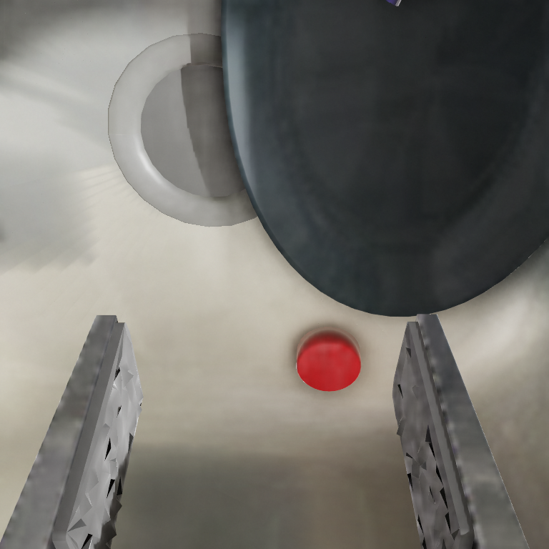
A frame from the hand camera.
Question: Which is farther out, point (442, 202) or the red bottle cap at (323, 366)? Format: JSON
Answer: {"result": "red bottle cap at (323, 366)"}

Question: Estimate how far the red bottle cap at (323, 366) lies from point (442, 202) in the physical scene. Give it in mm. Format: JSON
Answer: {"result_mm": 102}

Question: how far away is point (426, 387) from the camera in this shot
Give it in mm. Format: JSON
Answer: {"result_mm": 102}

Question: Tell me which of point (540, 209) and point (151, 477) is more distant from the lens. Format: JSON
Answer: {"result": "point (151, 477)"}

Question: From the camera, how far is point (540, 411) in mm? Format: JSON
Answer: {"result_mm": 283}

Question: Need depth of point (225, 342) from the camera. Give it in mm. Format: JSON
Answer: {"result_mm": 313}

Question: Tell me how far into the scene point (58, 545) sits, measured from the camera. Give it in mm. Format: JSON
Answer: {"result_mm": 83}

